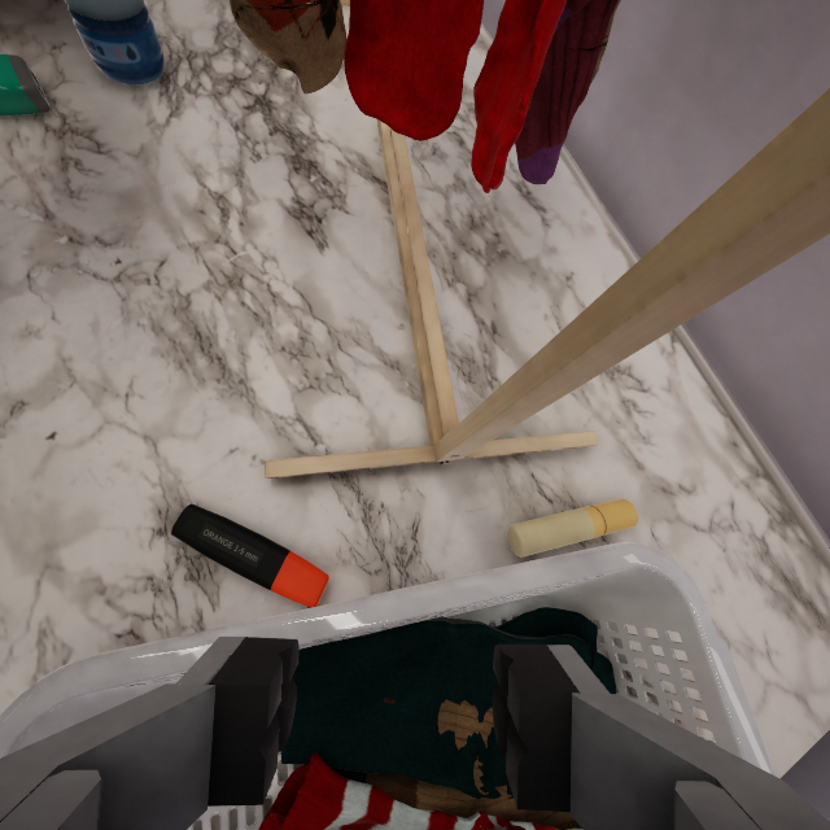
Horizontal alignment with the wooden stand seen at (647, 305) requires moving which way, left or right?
Right
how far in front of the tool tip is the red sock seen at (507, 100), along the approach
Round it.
Around 0.15 m
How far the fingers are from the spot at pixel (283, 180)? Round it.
Around 0.44 m
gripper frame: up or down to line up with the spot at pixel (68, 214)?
Up
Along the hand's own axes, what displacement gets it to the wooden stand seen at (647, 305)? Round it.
0.06 m to the right; 0.08 m up; 0.01 m forward
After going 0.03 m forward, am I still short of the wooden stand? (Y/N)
N
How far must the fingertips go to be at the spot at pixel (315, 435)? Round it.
Around 0.25 m
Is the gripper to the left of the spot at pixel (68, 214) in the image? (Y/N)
N
